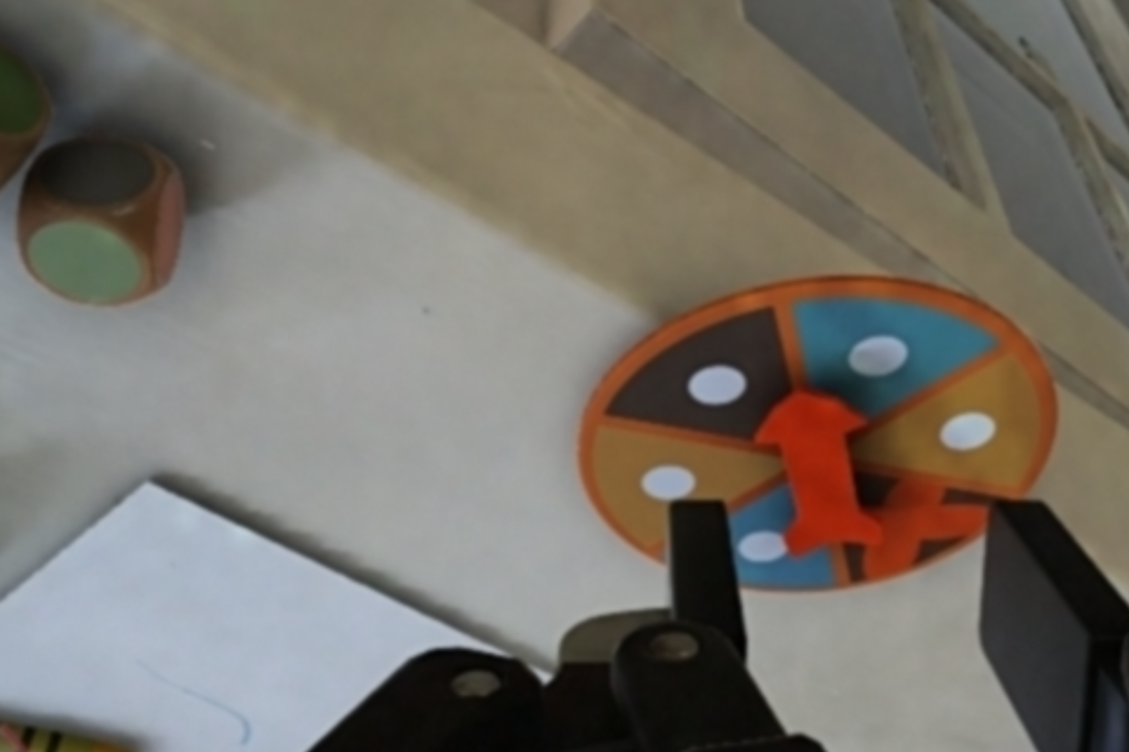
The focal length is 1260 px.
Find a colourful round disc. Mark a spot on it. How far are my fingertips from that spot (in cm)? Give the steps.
Where the fingertips would meet: pixel (849, 564), depth ~ 16.6 cm
Colourful round disc: pixel (767, 380), depth ~ 24.0 cm
Ahead = object depth - fingertip depth = 24.0 - 16.6 = 7.4 cm
Right of the fingertips ~ -0.6 cm
Down from the fingertips ~ -2.0 cm
Distance = sqrt(ahead**2 + right**2 + down**2) = sqrt(7.4**2 + (-0.6)**2 + (-2.0)**2) = 7.7 cm
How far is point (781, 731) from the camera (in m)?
0.10
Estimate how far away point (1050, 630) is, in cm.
14.0
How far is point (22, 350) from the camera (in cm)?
23.0
